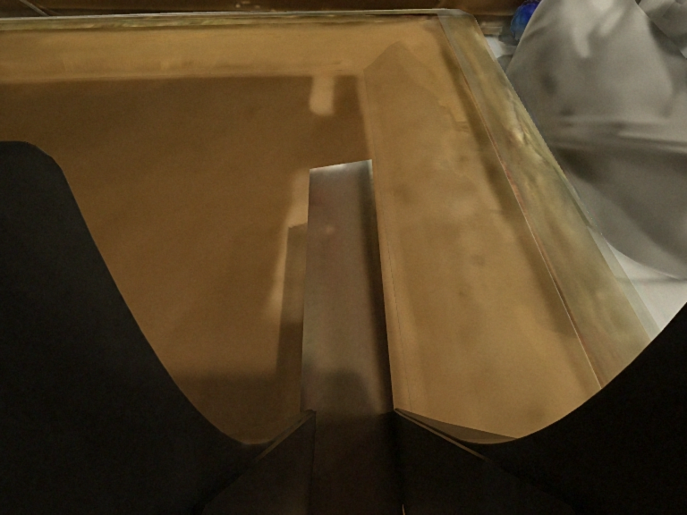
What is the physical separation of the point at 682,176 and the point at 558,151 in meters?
0.08

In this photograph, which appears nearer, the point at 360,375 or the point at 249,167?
the point at 360,375

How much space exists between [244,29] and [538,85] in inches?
12.77

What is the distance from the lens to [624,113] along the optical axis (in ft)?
0.73

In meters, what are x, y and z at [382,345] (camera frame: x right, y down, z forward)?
(0.014, 0.032, 0.115)

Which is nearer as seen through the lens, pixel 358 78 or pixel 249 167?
pixel 249 167

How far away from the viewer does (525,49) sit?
33.3 centimetres

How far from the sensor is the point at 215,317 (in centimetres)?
18.8

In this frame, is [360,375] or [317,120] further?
[317,120]

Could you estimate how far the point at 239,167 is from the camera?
25.5cm

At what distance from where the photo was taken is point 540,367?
16.7 centimetres

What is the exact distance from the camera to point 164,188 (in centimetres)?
24.3

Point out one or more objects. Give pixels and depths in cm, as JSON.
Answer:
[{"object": "long brown bar", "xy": [334, 231], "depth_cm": 14.3}]

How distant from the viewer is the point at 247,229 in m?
0.22

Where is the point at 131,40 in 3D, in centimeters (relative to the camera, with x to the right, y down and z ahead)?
(-24.0, -24.5, 35.5)

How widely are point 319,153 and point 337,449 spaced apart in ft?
0.73

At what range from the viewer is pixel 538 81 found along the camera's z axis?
0.936 ft

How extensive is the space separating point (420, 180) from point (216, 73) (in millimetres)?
253
